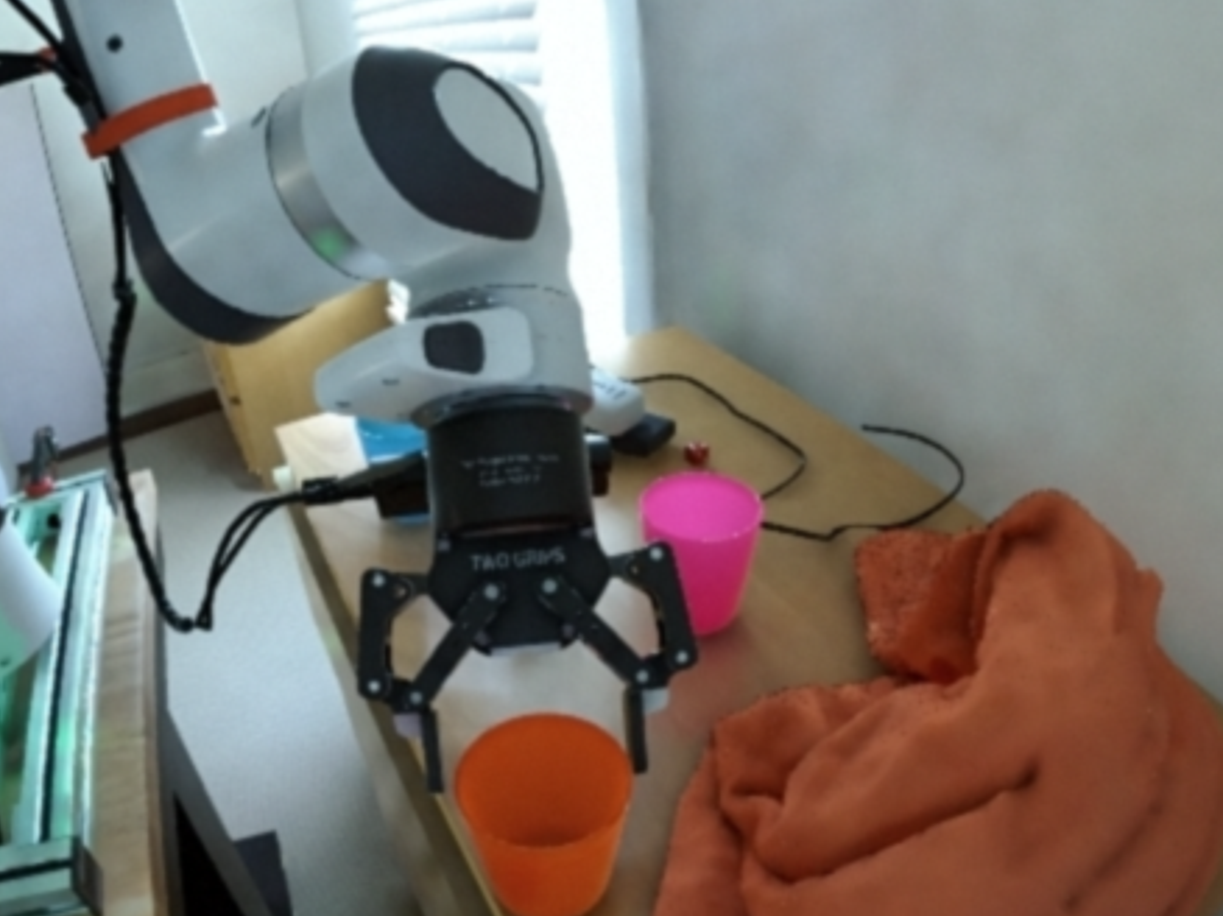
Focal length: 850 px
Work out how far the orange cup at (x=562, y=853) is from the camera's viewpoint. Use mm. ~324 millimetres
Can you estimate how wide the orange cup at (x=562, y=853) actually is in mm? ~73 millimetres
